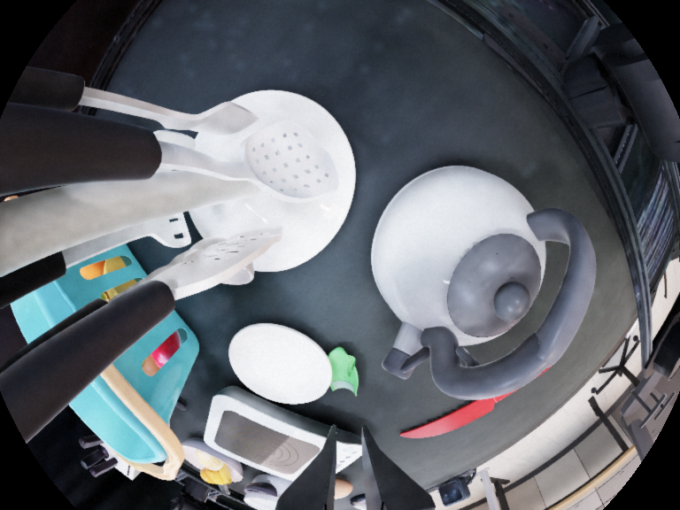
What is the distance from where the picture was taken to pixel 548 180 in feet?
0.503

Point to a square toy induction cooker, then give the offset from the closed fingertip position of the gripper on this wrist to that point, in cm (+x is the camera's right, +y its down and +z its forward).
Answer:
(266, 423), offset (-8.0, 5.4, 6.9)

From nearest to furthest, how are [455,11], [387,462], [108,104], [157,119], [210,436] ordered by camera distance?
[108,104] < [157,119] < [387,462] < [455,11] < [210,436]

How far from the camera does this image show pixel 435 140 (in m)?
0.156

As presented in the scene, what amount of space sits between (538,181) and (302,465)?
38.6 centimetres

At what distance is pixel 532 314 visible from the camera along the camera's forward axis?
188 millimetres

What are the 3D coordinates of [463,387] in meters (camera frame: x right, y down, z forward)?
(0.049, 0.053, 0.083)

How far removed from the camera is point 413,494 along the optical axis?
71mm

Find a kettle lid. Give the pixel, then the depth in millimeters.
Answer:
(514, 278), 98 millimeters

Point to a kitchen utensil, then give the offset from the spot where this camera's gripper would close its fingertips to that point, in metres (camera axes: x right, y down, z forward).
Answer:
[158, 297], offset (-0.044, -0.107, -0.096)

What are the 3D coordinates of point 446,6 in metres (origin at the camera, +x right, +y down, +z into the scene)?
(0.086, -0.201, 0.119)

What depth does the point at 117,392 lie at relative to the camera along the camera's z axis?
0.092 meters

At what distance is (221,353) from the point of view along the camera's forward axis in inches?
8.87

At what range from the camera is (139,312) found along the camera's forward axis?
0.036 metres

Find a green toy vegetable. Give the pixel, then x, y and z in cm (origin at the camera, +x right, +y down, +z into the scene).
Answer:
(343, 377), at (0.3, 11.4, 21.6)

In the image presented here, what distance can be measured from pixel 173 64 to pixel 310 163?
187 mm

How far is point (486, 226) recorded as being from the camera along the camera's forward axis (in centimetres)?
10.7

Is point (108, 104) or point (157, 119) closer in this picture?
point (108, 104)

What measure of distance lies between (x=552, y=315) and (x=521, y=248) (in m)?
0.044

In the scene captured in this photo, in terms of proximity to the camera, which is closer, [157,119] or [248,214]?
[157,119]

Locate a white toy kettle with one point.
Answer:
[415, 227]

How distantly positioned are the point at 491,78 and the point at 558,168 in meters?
0.094

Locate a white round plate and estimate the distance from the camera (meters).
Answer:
(267, 364), 0.219 meters
